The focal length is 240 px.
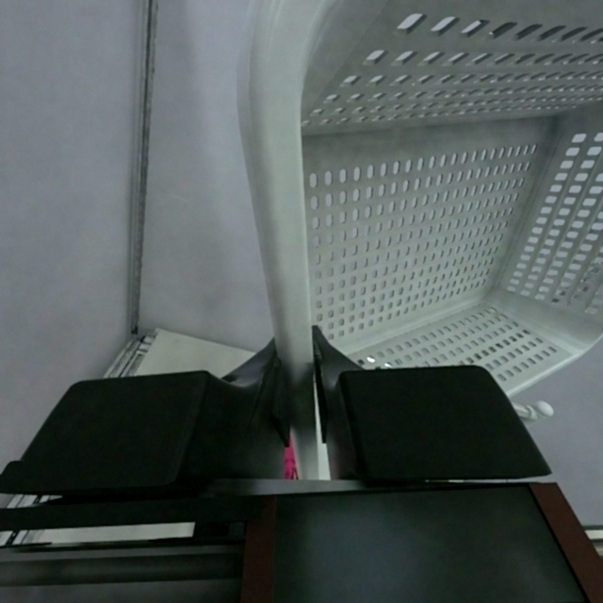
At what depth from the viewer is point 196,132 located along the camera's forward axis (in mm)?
477

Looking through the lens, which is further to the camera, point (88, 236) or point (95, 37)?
point (88, 236)

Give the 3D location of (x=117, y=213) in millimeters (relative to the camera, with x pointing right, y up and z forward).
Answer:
(-359, 172, 475)

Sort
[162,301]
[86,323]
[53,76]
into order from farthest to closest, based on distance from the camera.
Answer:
1. [162,301]
2. [86,323]
3. [53,76]

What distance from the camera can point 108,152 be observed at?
0.394 meters

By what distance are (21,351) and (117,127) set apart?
0.374 meters

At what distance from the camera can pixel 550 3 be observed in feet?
0.218

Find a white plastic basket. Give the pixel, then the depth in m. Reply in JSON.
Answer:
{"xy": [285, 95], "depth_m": 0.048}

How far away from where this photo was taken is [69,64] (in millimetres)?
280

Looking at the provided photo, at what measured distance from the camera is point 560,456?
681mm

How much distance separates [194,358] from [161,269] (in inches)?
11.23

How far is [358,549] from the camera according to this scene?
22 millimetres

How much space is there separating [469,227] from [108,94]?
20.24 inches

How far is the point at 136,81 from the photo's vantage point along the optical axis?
0.400 meters

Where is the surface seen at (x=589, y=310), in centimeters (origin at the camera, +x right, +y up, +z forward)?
(84.9, -2.6, 71.9)

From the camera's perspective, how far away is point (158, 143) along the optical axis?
19.10 inches

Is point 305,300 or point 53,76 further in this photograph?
point 53,76

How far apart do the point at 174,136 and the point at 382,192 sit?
0.448 m
